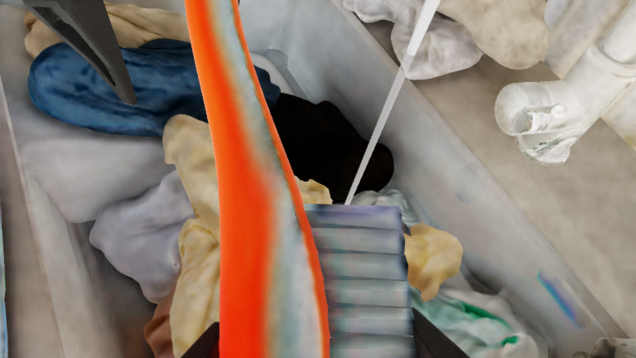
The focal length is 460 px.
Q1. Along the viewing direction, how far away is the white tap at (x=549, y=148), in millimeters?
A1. Approx. 382 millimeters.

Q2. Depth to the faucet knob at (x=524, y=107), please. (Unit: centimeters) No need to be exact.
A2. Approx. 34 centimeters.

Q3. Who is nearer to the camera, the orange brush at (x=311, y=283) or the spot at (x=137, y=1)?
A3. The orange brush at (x=311, y=283).

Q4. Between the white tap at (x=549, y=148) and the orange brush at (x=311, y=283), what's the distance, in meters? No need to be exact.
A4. Approx. 0.35 meters.

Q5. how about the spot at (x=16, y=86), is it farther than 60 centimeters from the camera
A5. Nope.

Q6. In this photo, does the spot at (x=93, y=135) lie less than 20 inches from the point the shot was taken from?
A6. Yep.

